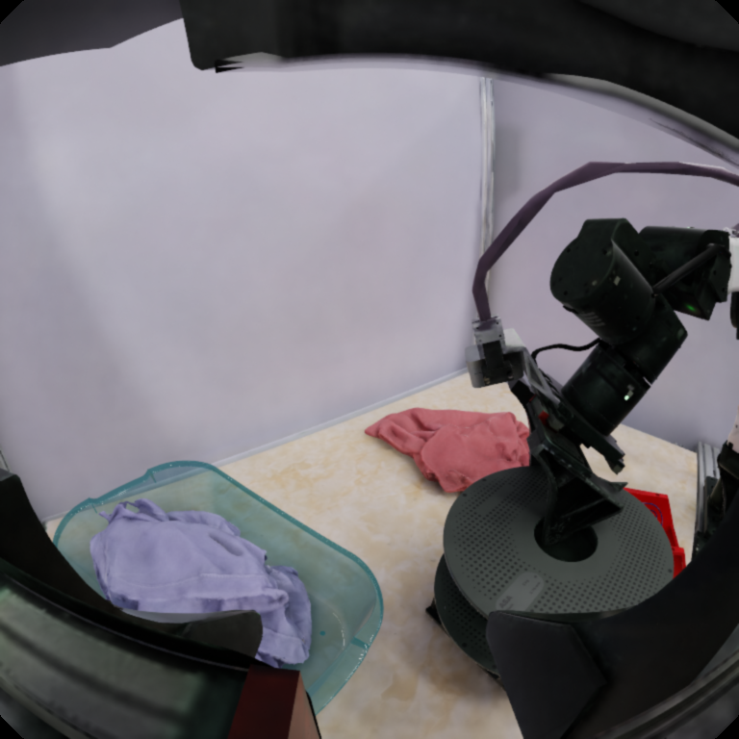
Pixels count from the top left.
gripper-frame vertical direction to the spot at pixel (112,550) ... down
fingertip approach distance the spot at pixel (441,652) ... 13.5 cm
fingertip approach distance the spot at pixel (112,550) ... 14.7 cm
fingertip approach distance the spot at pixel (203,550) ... 17.6 cm
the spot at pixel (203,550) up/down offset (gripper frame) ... 12.2 cm down
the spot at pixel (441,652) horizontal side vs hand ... right
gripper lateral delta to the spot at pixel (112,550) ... 28.0 cm to the left
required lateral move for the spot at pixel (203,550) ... left
